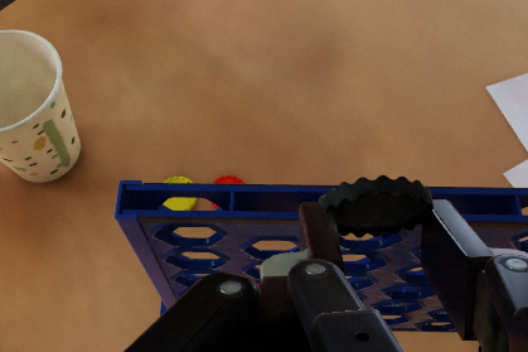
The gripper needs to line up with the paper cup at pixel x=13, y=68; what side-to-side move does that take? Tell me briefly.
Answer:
Maybe 22.4 centimetres left.
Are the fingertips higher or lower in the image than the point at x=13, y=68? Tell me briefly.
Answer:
The fingertips are lower in the image.
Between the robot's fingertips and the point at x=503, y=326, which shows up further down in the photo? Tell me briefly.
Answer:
The point at x=503, y=326 is further down in the photo.
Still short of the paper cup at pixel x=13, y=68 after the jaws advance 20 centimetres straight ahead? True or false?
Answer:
true
